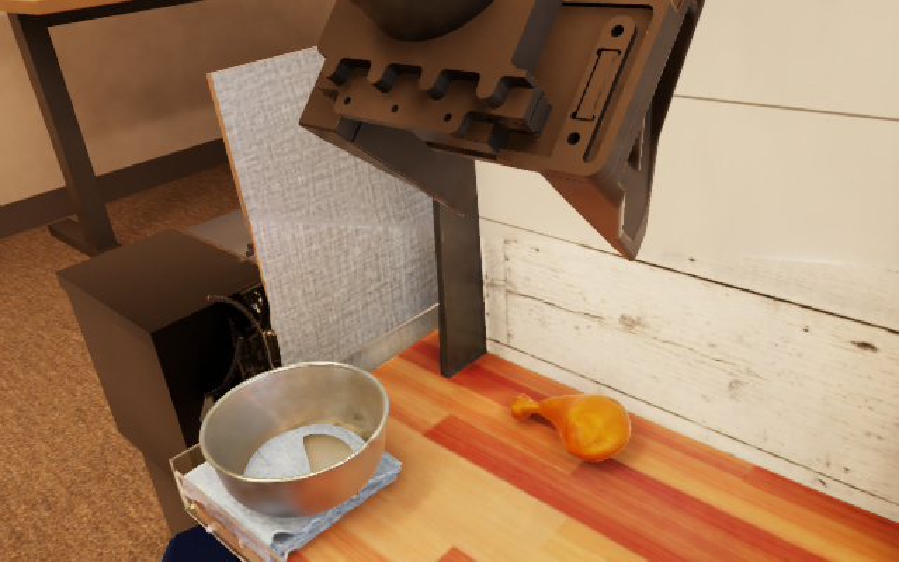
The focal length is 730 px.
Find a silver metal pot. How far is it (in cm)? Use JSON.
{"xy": [287, 395], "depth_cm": 50.5}
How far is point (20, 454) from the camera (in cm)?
135.5
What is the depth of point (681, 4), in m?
0.184
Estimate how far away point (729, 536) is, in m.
0.409
